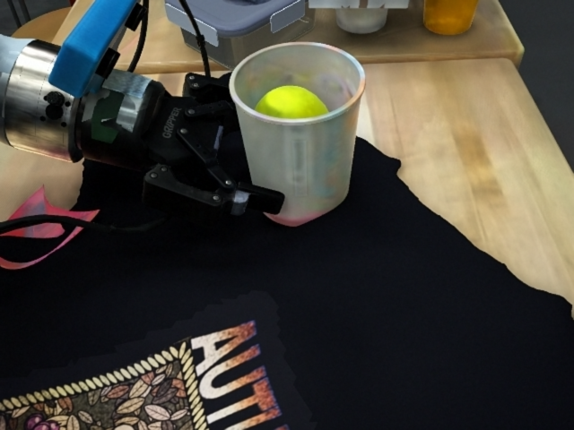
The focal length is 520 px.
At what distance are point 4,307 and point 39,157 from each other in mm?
199

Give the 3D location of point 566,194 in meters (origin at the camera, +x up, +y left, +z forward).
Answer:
(0.018, -0.248, 0.462)

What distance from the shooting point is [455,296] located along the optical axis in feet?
1.241

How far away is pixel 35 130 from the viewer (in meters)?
0.381

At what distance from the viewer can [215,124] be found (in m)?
0.432

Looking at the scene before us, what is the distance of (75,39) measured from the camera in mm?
312

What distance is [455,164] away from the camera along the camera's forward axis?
494mm

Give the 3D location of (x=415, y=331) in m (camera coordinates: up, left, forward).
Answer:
(-0.083, -0.093, 0.374)

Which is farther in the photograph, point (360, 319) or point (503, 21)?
point (503, 21)

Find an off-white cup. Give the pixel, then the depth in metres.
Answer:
(324, 165), 0.381 metres

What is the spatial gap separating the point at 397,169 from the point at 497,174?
92 mm

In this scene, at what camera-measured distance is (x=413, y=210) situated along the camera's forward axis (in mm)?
448

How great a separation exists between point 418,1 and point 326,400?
1.888ft

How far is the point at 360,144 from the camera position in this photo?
505 mm

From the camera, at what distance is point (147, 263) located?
0.410 m

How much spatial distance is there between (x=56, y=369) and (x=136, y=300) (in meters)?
0.069

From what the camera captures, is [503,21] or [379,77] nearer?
[379,77]

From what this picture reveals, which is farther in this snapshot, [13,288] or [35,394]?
[13,288]
